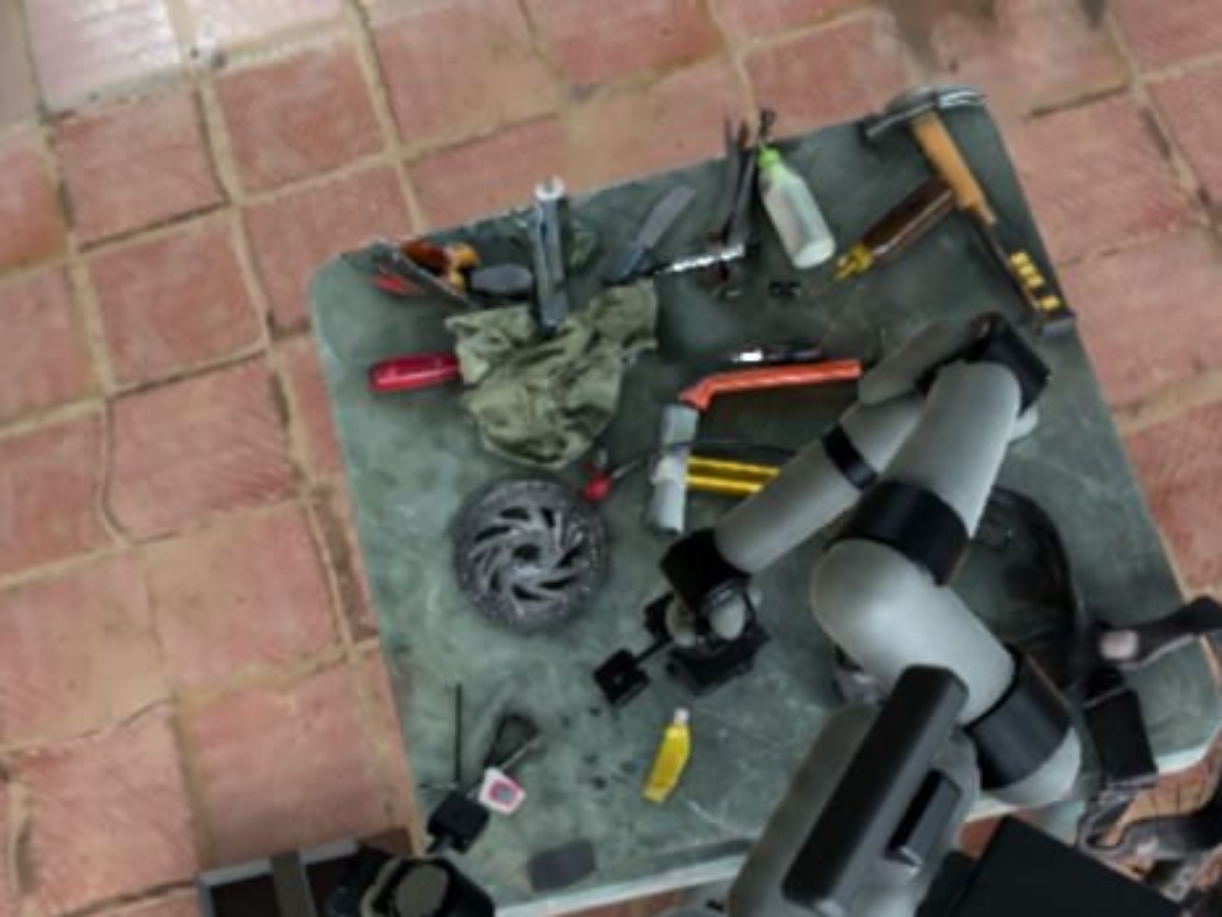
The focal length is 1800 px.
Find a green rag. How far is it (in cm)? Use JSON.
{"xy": [580, 364], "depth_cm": 189.1}
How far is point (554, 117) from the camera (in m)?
2.882
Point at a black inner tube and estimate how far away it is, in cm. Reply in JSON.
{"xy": [1123, 720], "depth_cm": 170.8}
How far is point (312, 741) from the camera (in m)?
2.580
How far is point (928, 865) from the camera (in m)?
1.236
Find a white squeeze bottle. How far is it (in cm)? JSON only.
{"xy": [794, 217], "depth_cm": 192.8}
